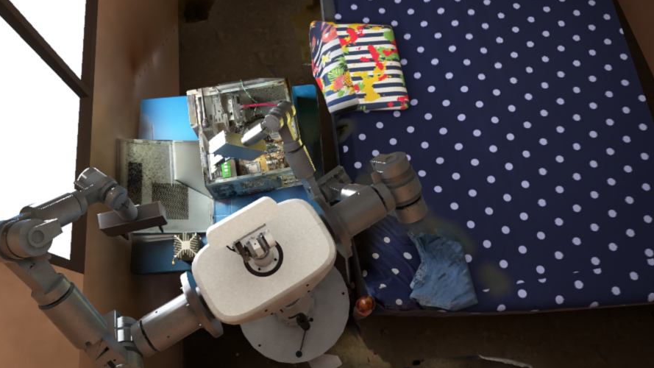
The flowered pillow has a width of 0.4 metres.
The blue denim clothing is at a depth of 1.8 metres.
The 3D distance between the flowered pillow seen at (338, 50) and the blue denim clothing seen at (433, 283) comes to 1.2 metres.
